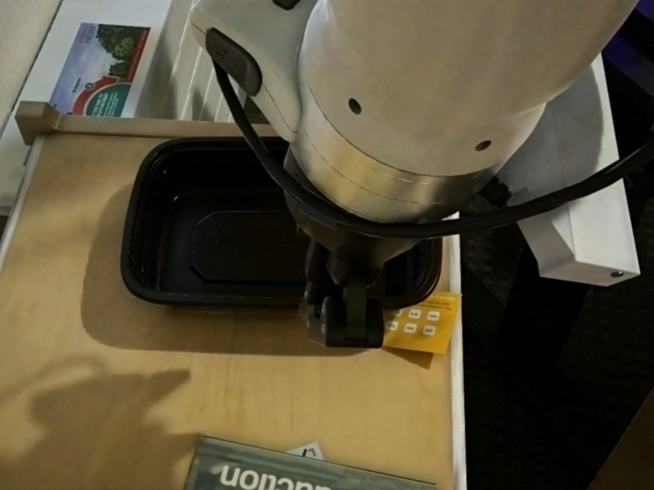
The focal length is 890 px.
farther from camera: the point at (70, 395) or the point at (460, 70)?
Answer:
the point at (70, 395)
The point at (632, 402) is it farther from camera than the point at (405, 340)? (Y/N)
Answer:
Y
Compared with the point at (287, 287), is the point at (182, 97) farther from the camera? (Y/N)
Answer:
Y
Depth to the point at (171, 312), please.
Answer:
25.2 in
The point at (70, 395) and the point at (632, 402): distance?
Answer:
39.6 in
